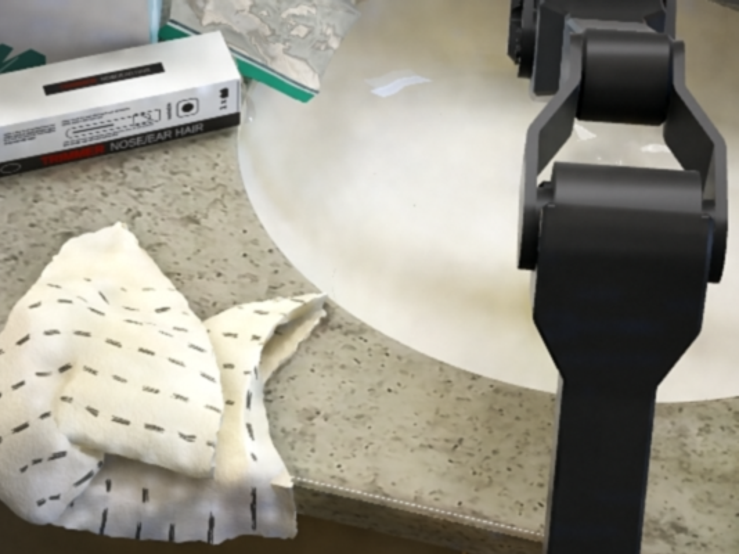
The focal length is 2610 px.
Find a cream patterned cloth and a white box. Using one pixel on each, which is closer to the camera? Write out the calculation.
Cream patterned cloth: at (123, 449), depth ≈ 136.4 cm
White box: at (144, 103), depth ≈ 151.3 cm
Compare the depths: 136.4 < 151.3
Closer to the camera: cream patterned cloth
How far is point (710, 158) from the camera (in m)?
1.09
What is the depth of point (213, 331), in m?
1.43
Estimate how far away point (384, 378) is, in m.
1.44
